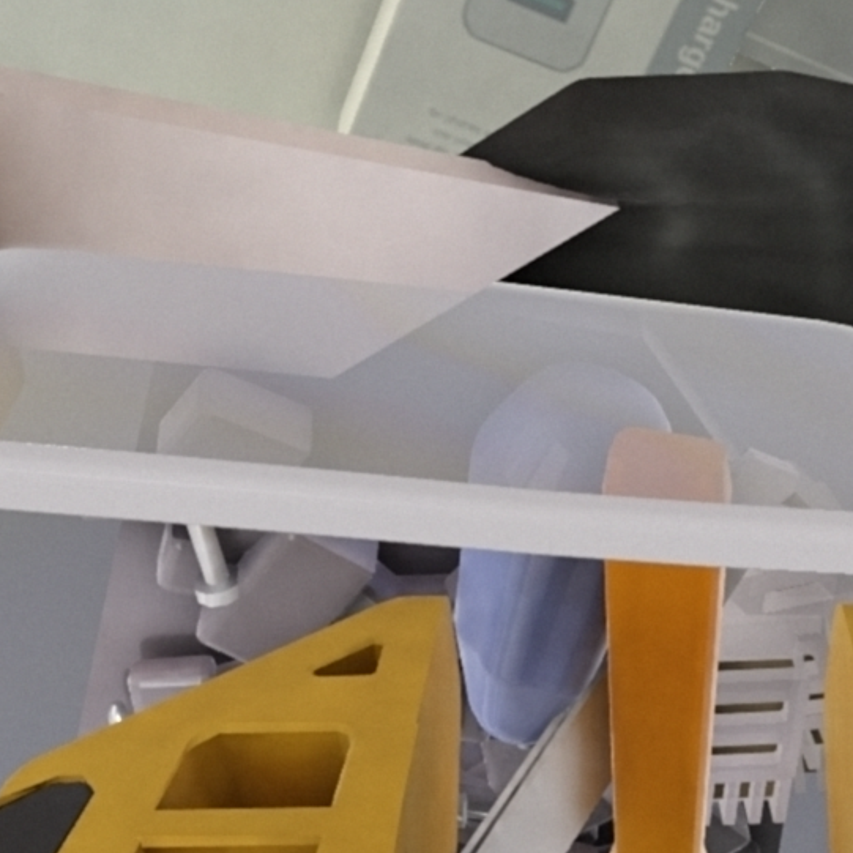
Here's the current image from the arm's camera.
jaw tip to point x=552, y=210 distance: 1.5 in.
